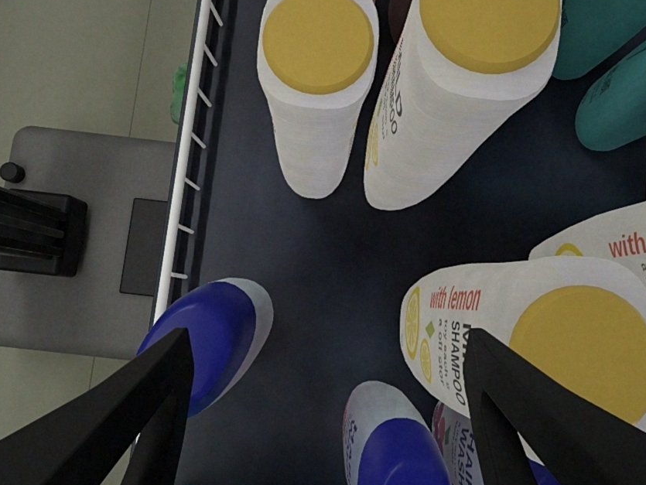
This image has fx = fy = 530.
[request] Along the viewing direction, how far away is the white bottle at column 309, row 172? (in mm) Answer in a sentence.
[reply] The white bottle at column 309, row 172 has a depth from the camera of 266 millimeters.
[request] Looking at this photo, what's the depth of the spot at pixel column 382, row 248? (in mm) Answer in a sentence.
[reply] The spot at pixel column 382, row 248 is at a depth of 368 millimeters.
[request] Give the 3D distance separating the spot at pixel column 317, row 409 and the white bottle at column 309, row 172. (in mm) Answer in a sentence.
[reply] The 3D distance between the spot at pixel column 317, row 409 and the white bottle at column 309, row 172 comes to 171 millimeters.
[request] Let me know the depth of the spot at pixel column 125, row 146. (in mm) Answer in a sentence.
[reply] The spot at pixel column 125, row 146 lies at roughly 1130 millimeters from the camera.
